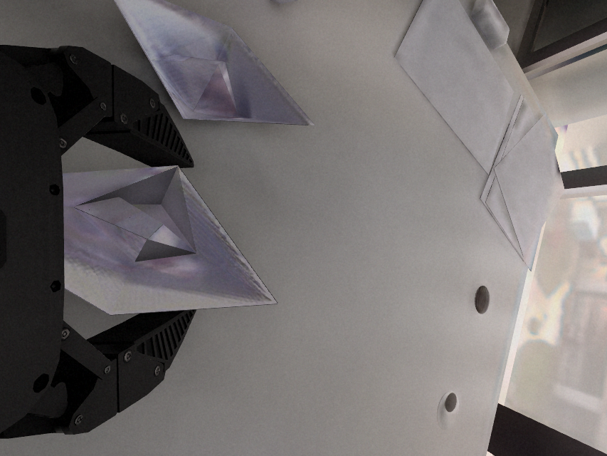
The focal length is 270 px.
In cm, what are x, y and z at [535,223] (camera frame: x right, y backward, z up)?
(51.6, -61.6, 1.1)

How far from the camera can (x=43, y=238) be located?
62 millimetres

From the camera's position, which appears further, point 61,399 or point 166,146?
point 166,146

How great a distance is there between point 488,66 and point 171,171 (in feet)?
2.069

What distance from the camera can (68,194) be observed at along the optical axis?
0.508 feet

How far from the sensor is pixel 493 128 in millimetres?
534

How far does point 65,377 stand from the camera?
0.096 meters

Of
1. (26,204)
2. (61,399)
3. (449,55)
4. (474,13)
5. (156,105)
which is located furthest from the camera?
(474,13)

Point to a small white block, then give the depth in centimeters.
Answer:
[487, 10], 48.8 centimeters

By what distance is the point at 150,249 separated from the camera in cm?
17.1

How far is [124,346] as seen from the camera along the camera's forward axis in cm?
11.4

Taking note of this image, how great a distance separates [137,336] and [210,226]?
0.266 feet

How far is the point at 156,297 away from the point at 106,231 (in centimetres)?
5.8

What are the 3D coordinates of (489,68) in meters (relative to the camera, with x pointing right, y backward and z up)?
(0.357, -0.531, 0.308)

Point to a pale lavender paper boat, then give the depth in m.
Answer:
[168, 258], 0.202 m

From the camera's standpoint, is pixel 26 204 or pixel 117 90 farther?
pixel 117 90

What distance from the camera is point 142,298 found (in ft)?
0.541

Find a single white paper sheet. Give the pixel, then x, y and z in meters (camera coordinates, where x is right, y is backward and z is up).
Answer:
[457, 63], at (0.266, -0.475, 0.286)

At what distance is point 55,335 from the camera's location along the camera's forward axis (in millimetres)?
65

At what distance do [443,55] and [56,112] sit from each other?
0.542m
